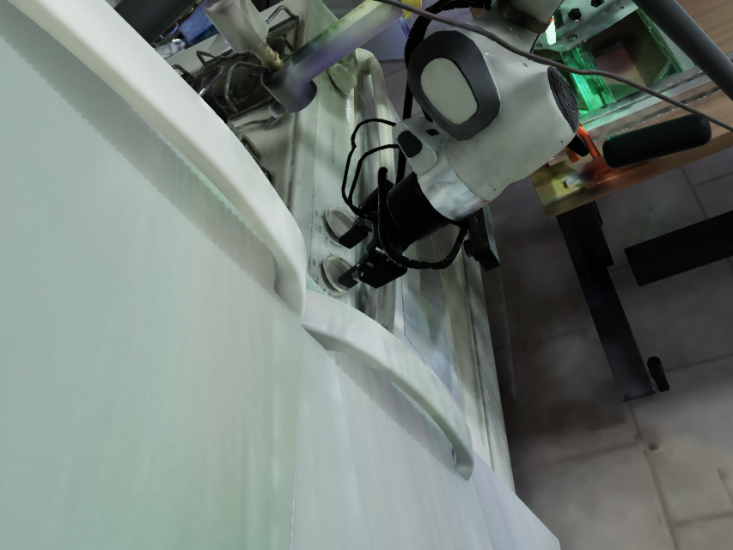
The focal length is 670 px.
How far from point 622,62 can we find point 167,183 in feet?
2.67

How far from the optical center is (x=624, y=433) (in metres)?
1.44

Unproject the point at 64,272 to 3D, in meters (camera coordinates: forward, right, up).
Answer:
(0.352, -0.158, 0.001)

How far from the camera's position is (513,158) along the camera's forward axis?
679 mm

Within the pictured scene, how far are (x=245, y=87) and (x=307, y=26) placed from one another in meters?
0.15

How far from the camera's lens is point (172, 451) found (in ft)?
1.27

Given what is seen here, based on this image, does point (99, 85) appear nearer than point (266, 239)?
Yes

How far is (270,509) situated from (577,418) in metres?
1.19

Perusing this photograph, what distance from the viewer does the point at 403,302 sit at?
108.8cm

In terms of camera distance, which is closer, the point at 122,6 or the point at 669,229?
the point at 122,6

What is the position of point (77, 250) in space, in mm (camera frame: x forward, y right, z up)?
(366, -157, 13)

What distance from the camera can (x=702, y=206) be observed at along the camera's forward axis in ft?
5.45

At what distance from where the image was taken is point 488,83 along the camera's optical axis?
0.66 meters

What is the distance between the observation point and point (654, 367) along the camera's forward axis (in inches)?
54.66

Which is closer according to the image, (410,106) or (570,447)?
(410,106)

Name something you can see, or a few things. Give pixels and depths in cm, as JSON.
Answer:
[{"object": "grate", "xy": [214, 80], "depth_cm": 114.1}]

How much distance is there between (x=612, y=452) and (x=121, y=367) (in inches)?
50.63

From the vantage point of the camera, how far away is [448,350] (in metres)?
1.26
